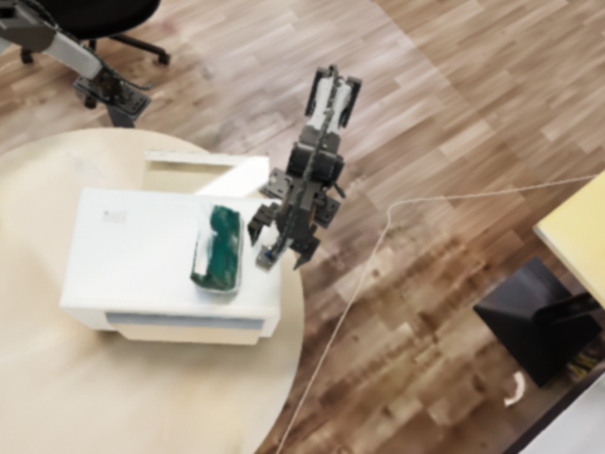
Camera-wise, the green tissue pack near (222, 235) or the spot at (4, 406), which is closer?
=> green tissue pack near (222, 235)
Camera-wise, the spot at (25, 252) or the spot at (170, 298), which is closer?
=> spot at (170, 298)
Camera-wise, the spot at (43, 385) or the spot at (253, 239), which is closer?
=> spot at (253, 239)
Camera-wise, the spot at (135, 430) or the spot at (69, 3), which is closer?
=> spot at (135, 430)
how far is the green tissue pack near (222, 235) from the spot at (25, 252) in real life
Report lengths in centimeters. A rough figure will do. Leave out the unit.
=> 61
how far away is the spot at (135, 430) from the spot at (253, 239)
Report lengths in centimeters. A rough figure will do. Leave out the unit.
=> 54
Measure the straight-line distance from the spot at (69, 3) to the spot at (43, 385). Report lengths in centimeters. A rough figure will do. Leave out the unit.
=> 144
